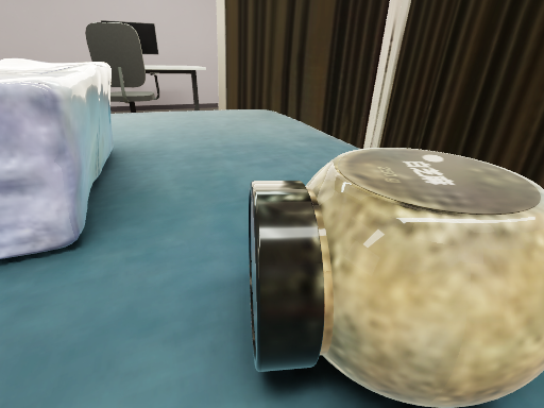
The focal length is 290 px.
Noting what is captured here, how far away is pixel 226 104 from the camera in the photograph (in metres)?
0.918

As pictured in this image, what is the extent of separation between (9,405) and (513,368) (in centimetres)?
14.9

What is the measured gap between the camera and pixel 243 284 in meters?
0.149

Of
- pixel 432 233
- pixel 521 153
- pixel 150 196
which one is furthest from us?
pixel 521 153

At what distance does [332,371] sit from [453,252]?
6.9cm

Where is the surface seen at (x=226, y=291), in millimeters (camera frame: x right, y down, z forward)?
(-22, 44, 144)

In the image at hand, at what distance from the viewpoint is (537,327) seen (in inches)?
2.62

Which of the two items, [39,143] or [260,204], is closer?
[260,204]

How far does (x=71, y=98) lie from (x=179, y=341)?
0.137 metres

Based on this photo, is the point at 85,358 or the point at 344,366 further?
the point at 85,358

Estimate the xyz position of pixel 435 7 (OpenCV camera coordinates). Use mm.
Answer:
(339, -407, 603)

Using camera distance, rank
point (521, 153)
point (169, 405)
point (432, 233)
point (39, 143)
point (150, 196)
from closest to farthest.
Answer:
1. point (432, 233)
2. point (169, 405)
3. point (39, 143)
4. point (150, 196)
5. point (521, 153)

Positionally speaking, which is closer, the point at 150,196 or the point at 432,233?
the point at 432,233

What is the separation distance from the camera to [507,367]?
0.225ft

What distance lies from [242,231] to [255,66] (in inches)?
30.34

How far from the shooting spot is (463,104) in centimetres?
56.0

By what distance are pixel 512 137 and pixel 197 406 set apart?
605 millimetres

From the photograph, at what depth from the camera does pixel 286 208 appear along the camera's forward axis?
0.085m

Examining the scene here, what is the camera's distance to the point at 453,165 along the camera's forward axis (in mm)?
103

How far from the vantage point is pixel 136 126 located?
47.7 centimetres

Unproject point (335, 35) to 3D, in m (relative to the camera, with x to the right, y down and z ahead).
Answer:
(0.164, -0.437, 0.752)

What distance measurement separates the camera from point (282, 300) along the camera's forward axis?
7.6cm

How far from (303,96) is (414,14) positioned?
0.318 metres
